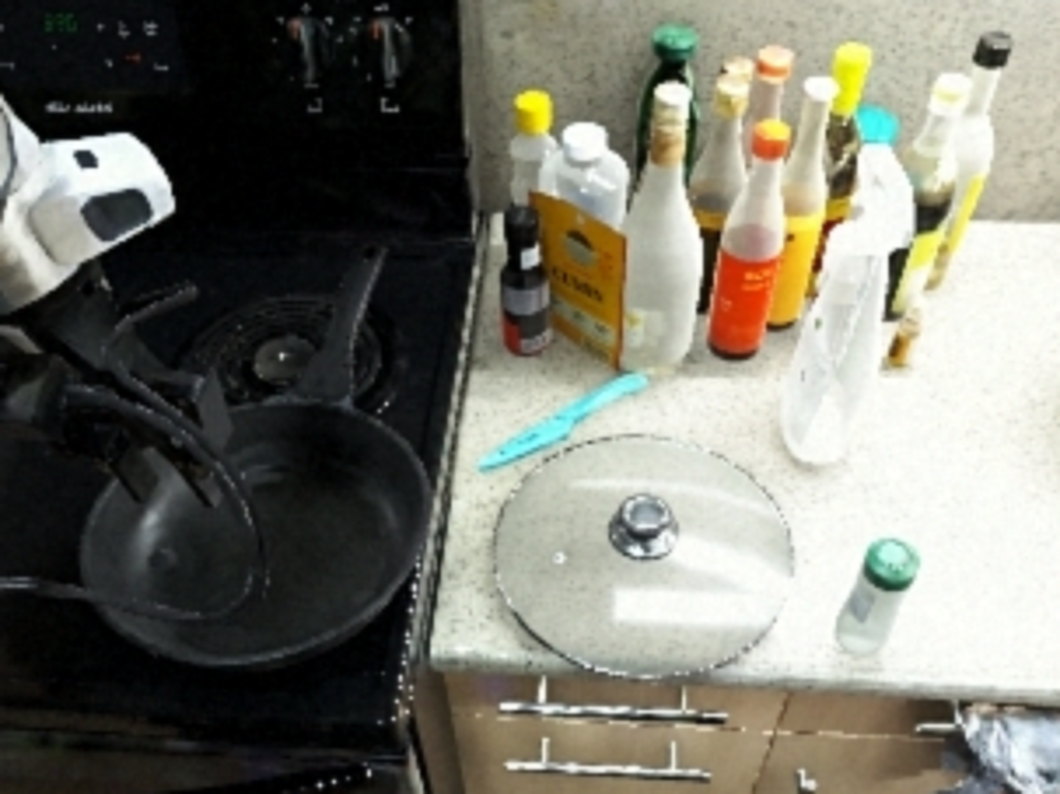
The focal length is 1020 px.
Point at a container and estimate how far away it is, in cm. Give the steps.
Pixel: (564, 176)
Edge pixels: (549, 157), (625, 196)
Span in the image = √((625 − 549)² + (196 − 157)²) = 85 px
True span ≈ 8.2 cm
Distance = focal length × true span ÷ span in the image = 1020 × 8.2 ÷ 85 = 98.4 cm
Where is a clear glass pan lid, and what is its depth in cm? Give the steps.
Pixel: (704, 554)
Edge pixels: (493, 557), (793, 557)
Span in the image = 793 − 493 = 300 px
True span ≈ 26.2 cm
Distance = focal length × true span ÷ span in the image = 1020 × 26.2 ÷ 300 = 89.1 cm
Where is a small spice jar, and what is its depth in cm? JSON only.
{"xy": [865, 610], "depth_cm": 79.0}
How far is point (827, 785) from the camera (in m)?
1.071
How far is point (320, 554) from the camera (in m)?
0.835
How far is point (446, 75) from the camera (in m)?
0.943
